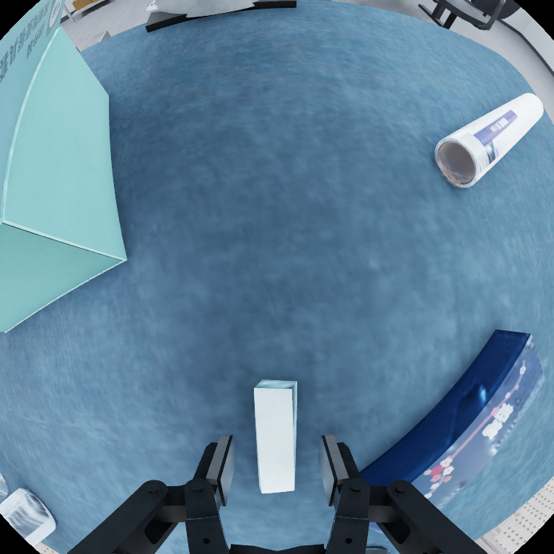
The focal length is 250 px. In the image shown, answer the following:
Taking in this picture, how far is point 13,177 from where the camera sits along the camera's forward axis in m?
0.048

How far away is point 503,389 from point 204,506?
0.167 m

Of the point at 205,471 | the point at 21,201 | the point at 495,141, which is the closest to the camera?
the point at 21,201

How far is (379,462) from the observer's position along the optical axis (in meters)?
0.121

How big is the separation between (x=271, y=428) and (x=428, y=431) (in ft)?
0.320

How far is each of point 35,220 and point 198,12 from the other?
0.276 m

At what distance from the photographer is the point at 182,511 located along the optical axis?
0.065 m

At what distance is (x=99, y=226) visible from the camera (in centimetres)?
11.0

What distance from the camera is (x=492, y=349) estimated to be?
0.124 metres

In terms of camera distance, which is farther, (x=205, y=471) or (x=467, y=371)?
(x=467, y=371)

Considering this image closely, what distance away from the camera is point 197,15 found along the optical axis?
0.154 metres

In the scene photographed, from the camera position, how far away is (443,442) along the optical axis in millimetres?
99

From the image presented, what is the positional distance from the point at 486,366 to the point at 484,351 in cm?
1.6

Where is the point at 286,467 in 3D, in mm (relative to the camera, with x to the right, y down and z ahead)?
(5, 111, 117)

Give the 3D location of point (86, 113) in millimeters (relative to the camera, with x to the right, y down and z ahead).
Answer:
(-127, -109, 108)

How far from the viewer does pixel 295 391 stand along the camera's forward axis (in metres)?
0.127

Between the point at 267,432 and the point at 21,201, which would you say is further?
the point at 267,432
